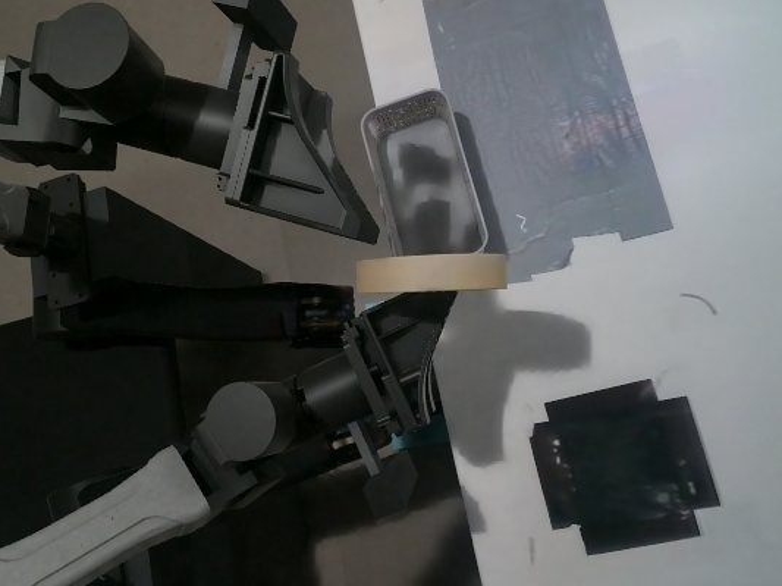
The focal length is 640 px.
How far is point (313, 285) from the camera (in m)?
0.94
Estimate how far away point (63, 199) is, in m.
0.95
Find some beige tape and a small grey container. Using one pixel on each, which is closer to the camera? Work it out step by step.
Beige tape: at (407, 276), depth: about 42.8 cm
Small grey container: at (423, 171), depth: about 70.2 cm
Compare the depths: 42.8 < 70.2
Closer: beige tape
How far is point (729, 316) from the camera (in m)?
0.60
